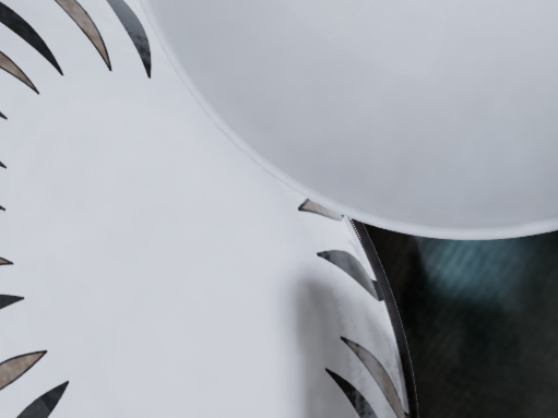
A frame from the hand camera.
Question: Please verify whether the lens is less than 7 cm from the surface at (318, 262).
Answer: no

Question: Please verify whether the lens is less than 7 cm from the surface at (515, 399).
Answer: no

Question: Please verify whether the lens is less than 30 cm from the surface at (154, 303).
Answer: yes

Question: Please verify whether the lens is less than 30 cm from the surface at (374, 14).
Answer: yes

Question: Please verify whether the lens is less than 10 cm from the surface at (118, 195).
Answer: no

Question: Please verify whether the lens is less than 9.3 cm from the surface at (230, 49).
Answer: no

